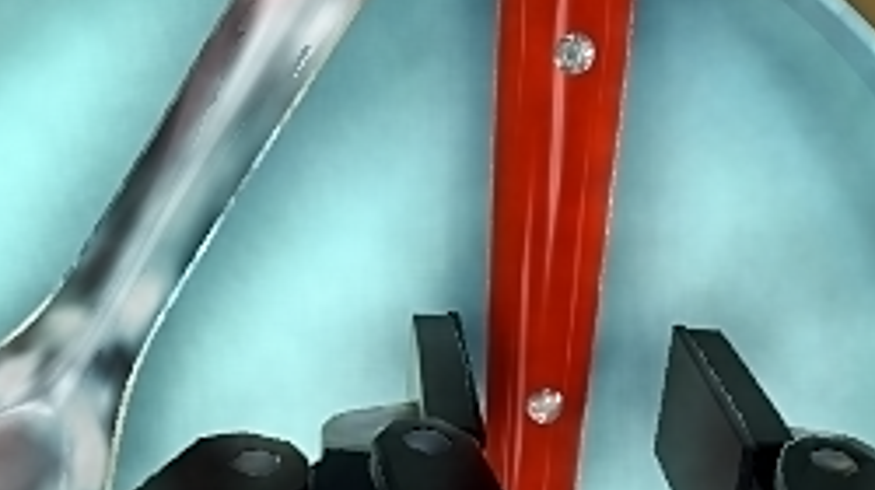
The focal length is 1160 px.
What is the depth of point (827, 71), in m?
0.155
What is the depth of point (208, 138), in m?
0.146
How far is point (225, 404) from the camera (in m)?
0.179
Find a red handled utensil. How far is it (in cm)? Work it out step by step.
Location: (551, 64)
Opposite edges: (490, 223), (605, 236)
Size in the image = sqrt((605 - 490)^2 + (236 - 223)^2) = 116 px
Actual size ≈ 1.6 cm
Distance = focal length * actual size / size in the image = 1160 * 1.6 / 116 = 16.0 cm
